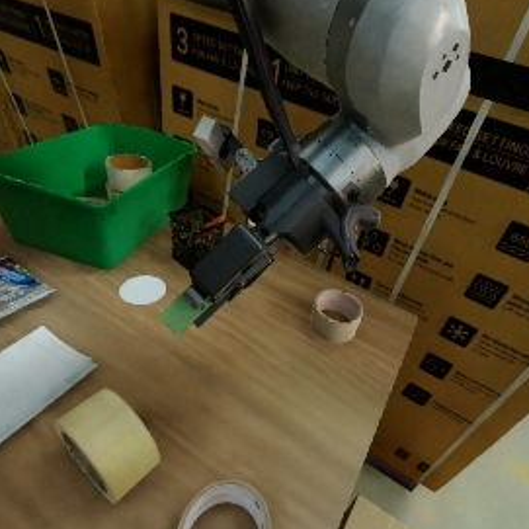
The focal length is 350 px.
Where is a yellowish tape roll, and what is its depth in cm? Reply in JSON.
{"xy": [120, 436], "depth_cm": 32.8}
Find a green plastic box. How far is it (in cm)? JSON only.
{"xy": [65, 174], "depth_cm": 70.4}
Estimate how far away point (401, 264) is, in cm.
70.9
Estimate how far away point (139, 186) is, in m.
0.605
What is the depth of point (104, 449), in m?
0.317
